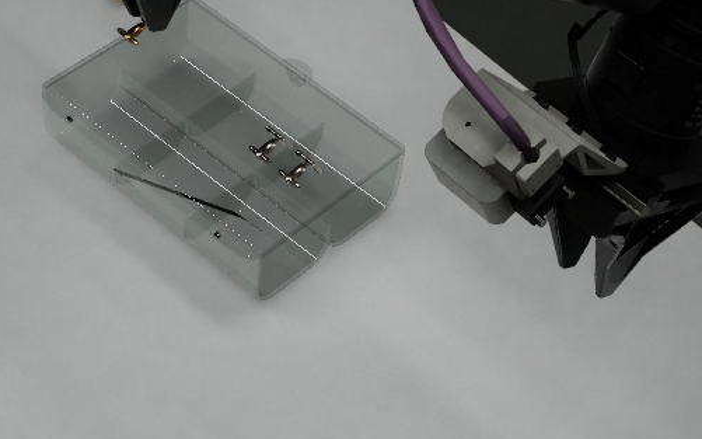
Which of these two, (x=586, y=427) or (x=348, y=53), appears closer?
(x=586, y=427)

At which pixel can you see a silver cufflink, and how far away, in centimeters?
(265,149), 101.4 centimeters

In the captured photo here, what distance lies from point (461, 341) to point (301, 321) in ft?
0.298

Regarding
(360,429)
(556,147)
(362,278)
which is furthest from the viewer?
(362,278)

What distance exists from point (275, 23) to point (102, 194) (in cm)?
18.9

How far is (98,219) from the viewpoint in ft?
3.426

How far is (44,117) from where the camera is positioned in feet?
3.596

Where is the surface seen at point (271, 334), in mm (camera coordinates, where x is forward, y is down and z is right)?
(999, 64, -45)

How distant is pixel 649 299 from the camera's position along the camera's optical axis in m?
1.042

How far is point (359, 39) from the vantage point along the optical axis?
1.170m

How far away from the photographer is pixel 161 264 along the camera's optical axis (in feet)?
3.365

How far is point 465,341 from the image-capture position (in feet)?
3.309

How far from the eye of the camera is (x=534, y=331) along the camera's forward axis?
40.08 inches

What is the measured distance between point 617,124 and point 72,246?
0.376 metres

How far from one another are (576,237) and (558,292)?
166mm

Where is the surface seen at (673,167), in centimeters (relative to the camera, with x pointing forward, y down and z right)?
(78.2, -2.3, 14.2)

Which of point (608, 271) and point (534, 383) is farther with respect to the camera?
point (534, 383)

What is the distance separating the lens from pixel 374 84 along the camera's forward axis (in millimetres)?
1143
